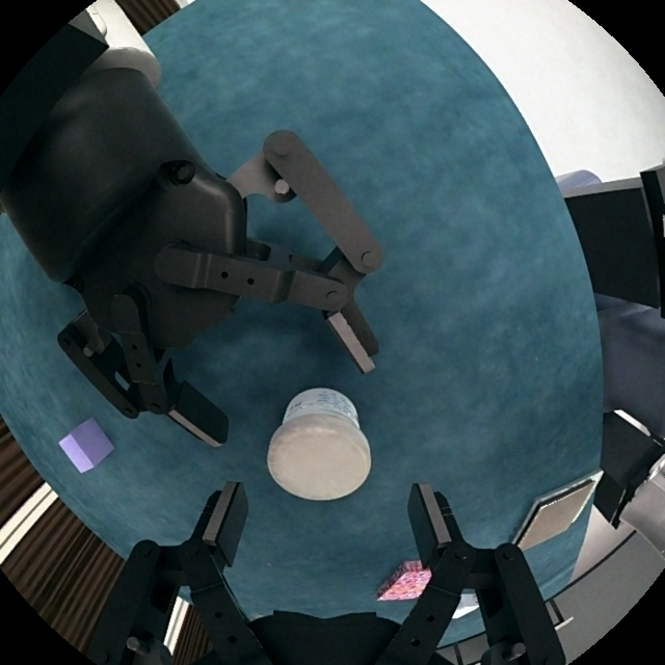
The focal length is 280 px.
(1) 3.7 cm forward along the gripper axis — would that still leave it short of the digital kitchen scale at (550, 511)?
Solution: Yep
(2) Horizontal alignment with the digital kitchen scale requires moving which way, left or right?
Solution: Right
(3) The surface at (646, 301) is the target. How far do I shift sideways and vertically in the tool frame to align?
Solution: Right 37.6 cm and up 9.5 cm
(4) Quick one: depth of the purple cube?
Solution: ~16.4 cm
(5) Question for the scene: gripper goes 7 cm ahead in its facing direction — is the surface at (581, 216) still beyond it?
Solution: Yep
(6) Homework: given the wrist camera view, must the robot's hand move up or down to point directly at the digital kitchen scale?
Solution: Down
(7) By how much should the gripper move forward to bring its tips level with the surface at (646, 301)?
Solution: ~8.7 cm
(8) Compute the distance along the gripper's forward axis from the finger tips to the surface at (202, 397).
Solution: ~3.4 cm
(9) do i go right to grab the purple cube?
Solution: Nope
